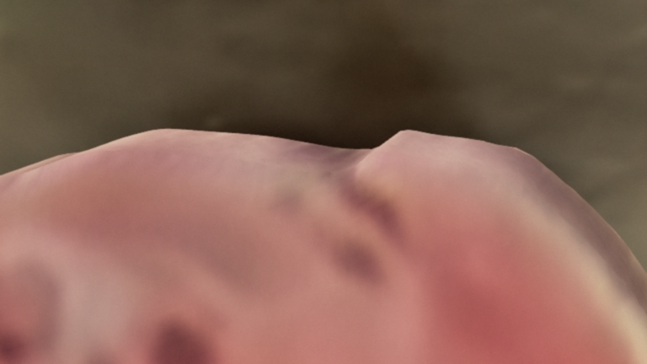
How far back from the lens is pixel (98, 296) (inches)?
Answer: 2.6 inches
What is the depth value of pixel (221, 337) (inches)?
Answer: 2.6 inches
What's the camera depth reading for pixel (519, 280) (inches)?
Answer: 2.5 inches
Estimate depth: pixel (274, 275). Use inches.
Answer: 2.6 inches
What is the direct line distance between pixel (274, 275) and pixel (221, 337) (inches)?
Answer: 0.3 inches
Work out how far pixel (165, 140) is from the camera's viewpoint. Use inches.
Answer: 3.0 inches
